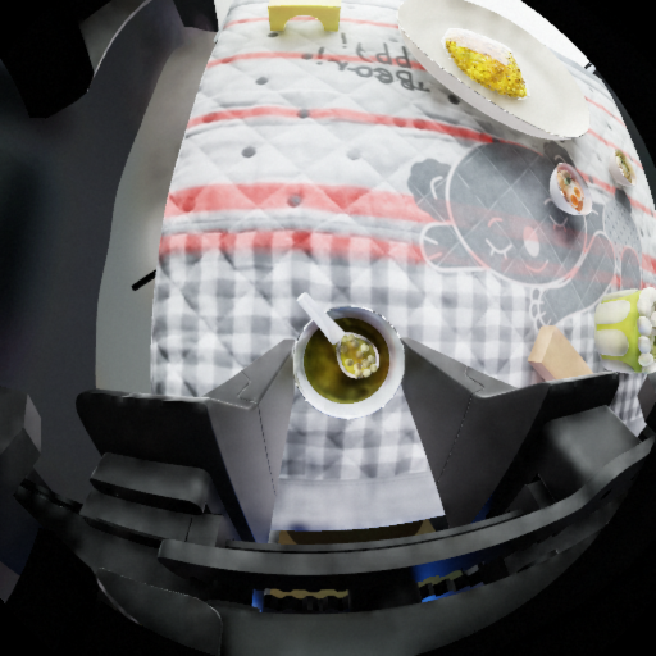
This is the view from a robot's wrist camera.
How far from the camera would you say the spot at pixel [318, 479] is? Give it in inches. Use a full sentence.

The range from the camera to the spot at pixel [318, 479] is 6.0 inches.

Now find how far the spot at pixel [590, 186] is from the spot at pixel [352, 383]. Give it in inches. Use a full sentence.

The direct distance between the spot at pixel [352, 383] and the spot at pixel [590, 186] works out to 11.0 inches.

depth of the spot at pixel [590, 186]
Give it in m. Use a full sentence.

The spot at pixel [590, 186] has a depth from the camera of 0.167 metres.

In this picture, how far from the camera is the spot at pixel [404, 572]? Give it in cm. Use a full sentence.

The spot at pixel [404, 572] appears at a camera distance of 2.7 centimetres.

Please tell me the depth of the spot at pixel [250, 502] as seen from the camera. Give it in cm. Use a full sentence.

From the lens, the spot at pixel [250, 502] is about 5.4 centimetres away.

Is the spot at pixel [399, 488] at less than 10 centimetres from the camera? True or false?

false

